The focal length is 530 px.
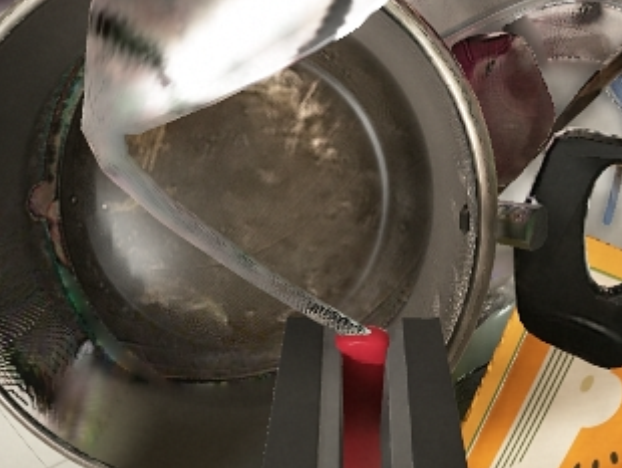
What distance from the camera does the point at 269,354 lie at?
0.812 ft

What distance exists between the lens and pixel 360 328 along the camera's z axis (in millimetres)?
83

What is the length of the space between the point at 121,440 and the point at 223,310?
0.260ft

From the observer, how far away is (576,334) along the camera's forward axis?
155mm

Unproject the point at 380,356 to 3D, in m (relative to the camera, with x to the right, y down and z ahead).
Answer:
(0.011, 0.020, 0.085)

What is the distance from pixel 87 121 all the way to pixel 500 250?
0.332m

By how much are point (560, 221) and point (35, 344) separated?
0.670 feet

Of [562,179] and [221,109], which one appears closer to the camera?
[562,179]

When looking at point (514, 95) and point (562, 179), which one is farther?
point (514, 95)

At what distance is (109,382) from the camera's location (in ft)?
0.717

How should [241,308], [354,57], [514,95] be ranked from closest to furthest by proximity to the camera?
1. [354,57]
2. [241,308]
3. [514,95]

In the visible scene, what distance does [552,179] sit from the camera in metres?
0.145

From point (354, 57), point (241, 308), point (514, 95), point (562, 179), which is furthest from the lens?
point (514, 95)

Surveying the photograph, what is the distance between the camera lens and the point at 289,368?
0.267ft

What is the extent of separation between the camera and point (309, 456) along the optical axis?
0.069 meters

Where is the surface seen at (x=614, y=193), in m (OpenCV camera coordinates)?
(0.228, -0.035, 0.353)

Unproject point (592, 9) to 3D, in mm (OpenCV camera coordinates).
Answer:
(185, -156, 299)

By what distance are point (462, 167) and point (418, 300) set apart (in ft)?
0.217

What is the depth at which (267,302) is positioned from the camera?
244 mm

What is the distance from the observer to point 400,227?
23.1cm

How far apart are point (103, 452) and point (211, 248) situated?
146mm

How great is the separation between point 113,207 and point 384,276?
12.9 centimetres

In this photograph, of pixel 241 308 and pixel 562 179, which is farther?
pixel 241 308
